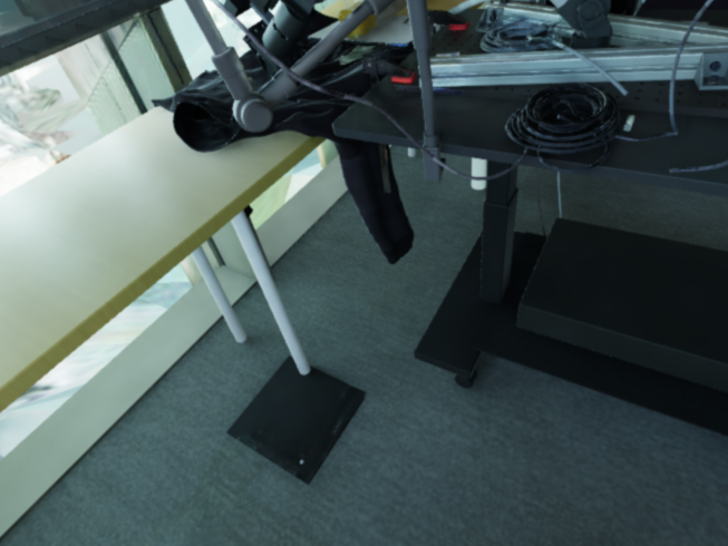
[INFO] farther from viewpoint the coiled black cable at (580, 95) vs the point at (712, 327): The point at (712, 327)
[INFO] the point at (25, 294) observed depth: 61.8 cm
[INFO] distance from camera to the point at (197, 449): 118.7 cm
